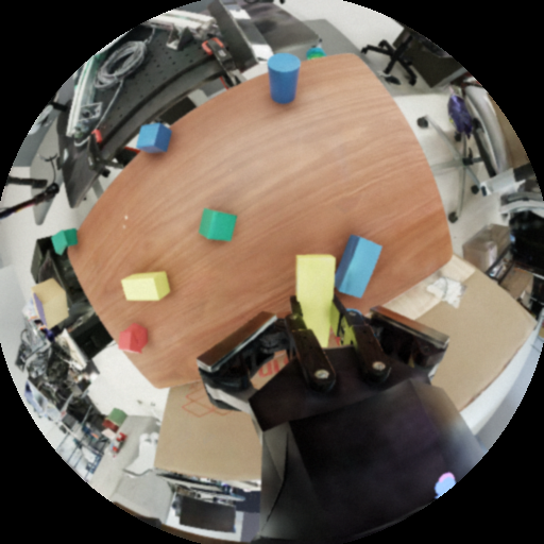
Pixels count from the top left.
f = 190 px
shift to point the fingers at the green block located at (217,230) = Left: 9.4 cm / up: 6.4 cm.
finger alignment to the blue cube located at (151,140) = Left: 17.0 cm / up: 17.3 cm.
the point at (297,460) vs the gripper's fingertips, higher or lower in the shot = Lower.
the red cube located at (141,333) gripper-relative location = Left: 23.6 cm / down: 8.0 cm / forward: 4.4 cm.
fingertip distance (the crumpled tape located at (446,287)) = 21.6 cm.
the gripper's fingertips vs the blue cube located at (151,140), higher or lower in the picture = Lower.
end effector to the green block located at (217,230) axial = 3.9 cm.
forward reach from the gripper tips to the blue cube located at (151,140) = 2.4 cm.
